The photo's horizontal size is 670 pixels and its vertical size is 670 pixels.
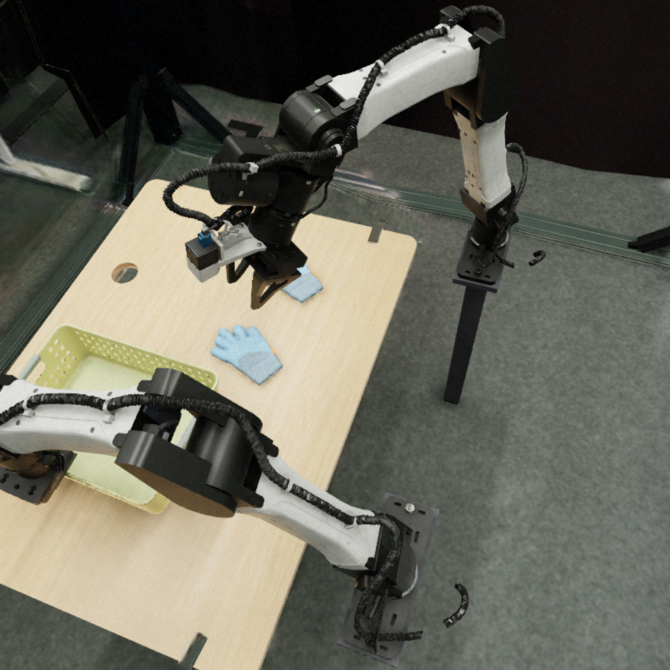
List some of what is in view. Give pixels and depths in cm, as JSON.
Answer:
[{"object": "plain light blue glove", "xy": [250, 355], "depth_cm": 101.4}]

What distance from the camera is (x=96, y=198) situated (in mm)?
2163

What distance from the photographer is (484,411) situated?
1622 millimetres

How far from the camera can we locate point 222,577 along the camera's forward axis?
32.90 inches

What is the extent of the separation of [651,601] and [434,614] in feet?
1.599

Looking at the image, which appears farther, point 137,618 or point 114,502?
point 114,502

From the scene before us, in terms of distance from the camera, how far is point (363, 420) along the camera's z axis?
1629 millimetres

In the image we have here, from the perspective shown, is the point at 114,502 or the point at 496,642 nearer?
the point at 114,502

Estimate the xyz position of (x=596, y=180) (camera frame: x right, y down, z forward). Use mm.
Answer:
(901, -534, 2067)

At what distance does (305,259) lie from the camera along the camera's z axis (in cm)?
77.0

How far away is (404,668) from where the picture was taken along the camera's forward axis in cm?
130.4

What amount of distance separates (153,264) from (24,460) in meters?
0.555

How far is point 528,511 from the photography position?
4.824 ft

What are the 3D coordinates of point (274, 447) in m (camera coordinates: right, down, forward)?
(-0.059, 0.110, 0.584)

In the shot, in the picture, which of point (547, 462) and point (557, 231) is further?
point (557, 231)

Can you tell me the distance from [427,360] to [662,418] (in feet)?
2.076

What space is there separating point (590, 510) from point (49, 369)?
1.249 metres

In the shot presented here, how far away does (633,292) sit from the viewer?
5.917 ft
